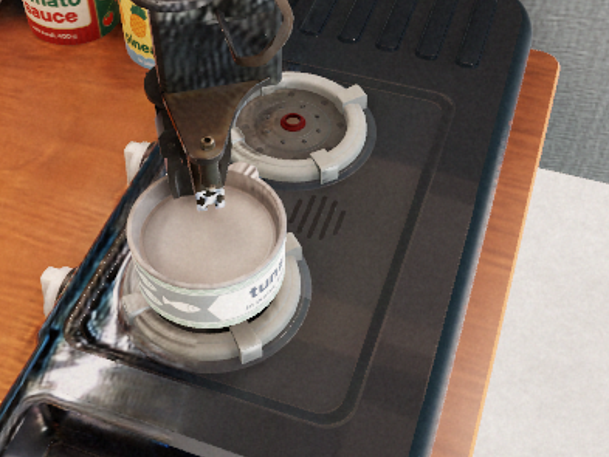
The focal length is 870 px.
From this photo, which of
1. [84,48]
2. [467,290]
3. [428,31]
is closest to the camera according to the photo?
[467,290]

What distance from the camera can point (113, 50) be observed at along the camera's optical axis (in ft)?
1.869

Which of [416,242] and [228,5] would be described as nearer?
[228,5]

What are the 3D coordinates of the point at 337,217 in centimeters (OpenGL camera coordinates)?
(1.6, 0.5, -42.7)

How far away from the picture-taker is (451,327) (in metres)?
0.388

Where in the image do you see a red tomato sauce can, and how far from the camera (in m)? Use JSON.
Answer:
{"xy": [64, 6], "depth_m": 0.548}

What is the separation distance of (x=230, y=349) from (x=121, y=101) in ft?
0.750

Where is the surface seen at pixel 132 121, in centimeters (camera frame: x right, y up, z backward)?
(-10.6, 6.6, -52.6)

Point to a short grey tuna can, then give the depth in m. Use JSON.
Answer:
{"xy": [227, 259], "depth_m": 0.357}

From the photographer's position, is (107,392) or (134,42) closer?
(107,392)

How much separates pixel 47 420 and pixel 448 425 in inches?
7.04

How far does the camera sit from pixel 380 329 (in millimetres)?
384

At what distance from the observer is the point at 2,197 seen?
0.484 m

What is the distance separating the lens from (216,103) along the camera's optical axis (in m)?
0.317

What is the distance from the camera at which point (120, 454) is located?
36.7 cm

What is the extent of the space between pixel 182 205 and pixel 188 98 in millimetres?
69

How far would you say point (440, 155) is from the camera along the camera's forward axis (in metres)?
0.453

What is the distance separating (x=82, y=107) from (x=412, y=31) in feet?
0.685

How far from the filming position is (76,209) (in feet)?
1.572
